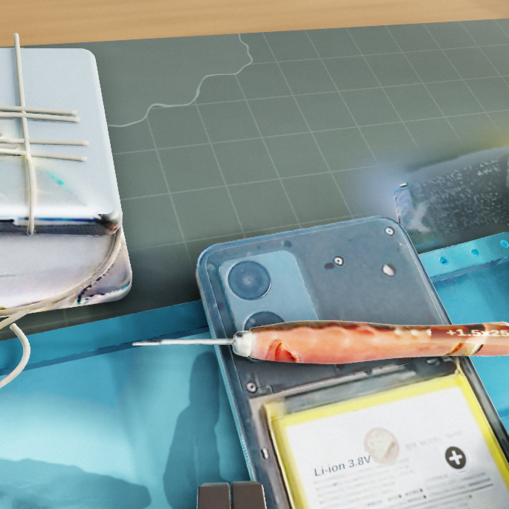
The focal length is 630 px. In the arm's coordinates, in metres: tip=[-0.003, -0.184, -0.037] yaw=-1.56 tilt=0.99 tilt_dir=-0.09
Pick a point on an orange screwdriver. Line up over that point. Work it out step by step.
Orange screwdriver: at (469, 342)
Where the gripper would land: (219, 502)
Offset right in the image ~ 0.071 m
Offset up in the image ~ 0.037 m
Image right, in the arm's axes = (cos(yaw), sin(yaw)) = (cos(-1.56), sin(-1.56)) = (0.011, -1.000)
Image up, in the arm's axes = (-sin(yaw), cos(yaw)) = (1.000, 0.011)
Move = offset right * image right + offset up * image up = 0.071 * (0.011, -1.000) + 0.037 * (1.000, 0.011) = (0.038, -0.071) m
Goal = tip + move = (-0.003, -0.184) + (0.038, -0.071) = (0.035, -0.255) m
Length of the move = sqrt(0.038**2 + (-0.071)**2) = 0.081 m
Lined up already (within 0.02 m)? 0.081 >= 0.02, so no
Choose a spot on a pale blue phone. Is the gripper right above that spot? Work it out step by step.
Pale blue phone: at (3, 107)
Where the gripper would land: (219, 502)
Offset right in the image ~ -0.081 m
Offset up in the image ~ 0.136 m
Image right, in the arm's axes = (cos(yaw), sin(yaw)) = (cos(-1.56), sin(-1.56)) = (0.011, -1.000)
Image up, in the arm's axes = (-sin(yaw), cos(yaw)) = (1.000, 0.011)
Move = offset right * image right + offset up * image up = -0.081 * (0.011, -1.000) + 0.136 * (1.000, 0.011) = (0.135, 0.082) m
Goal = tip + move = (-0.003, -0.184) + (0.135, 0.082) = (0.132, -0.102) m
Length of the move = sqrt(0.135**2 + 0.082**2) = 0.158 m
Lined up (within 0.02 m)? 0.158 >= 0.02, so no
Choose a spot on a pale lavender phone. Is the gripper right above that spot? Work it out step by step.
Pale lavender phone: at (15, 276)
Where the gripper would land: (219, 502)
Offset right in the image ~ -0.068 m
Offset up in the image ~ 0.070 m
Image right, in the arm's axes = (cos(yaw), sin(yaw)) = (cos(-1.56), sin(-1.56)) = (0.011, -1.000)
Image up, in the arm's axes = (-sin(yaw), cos(yaw)) = (1.000, 0.011)
Move = offset right * image right + offset up * image up = -0.068 * (0.011, -1.000) + 0.070 * (1.000, 0.011) = (0.069, 0.069) m
Goal = tip + move = (-0.003, -0.184) + (0.069, 0.069) = (0.066, -0.115) m
Length of the move = sqrt(0.069**2 + 0.069**2) = 0.098 m
Lined up (within 0.02 m)? 0.098 >= 0.02, so no
